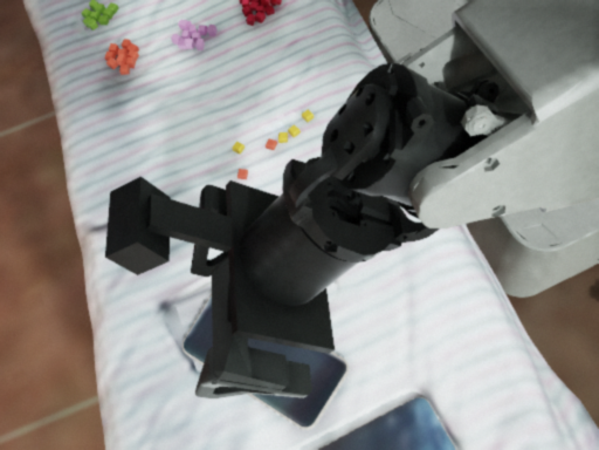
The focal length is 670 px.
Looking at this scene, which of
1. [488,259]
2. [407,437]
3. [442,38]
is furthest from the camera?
[488,259]

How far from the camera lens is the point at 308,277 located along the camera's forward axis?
366 mm

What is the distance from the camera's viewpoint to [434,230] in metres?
0.36

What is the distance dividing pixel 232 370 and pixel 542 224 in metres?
0.65

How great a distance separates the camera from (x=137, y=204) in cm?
35.0

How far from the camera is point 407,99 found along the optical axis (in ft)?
0.96

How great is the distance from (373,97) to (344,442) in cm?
38.7

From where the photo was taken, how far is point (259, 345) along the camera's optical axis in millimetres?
644

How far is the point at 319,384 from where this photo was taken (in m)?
0.62

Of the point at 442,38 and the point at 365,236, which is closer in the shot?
the point at 442,38

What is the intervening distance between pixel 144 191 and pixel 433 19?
2.698 feet

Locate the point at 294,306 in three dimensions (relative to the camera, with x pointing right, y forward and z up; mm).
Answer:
(-3, 392, -47)

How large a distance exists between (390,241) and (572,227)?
2.003ft

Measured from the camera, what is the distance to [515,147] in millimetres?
278

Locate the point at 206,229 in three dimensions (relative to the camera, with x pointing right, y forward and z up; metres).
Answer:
(-0.050, 0.364, -0.002)

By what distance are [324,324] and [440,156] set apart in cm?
14.3

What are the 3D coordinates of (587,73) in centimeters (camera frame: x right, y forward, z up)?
(11.4, 26.6, 6.0)

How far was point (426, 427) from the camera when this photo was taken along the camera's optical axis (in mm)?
595

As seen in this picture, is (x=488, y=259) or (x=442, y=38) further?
(x=488, y=259)

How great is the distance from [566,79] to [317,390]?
1.374ft

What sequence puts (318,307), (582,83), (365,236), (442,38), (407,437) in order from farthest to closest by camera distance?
(407,437) → (318,307) → (365,236) → (442,38) → (582,83)

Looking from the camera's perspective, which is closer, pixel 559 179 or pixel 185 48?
pixel 559 179

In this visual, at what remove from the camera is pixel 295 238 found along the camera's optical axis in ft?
1.16
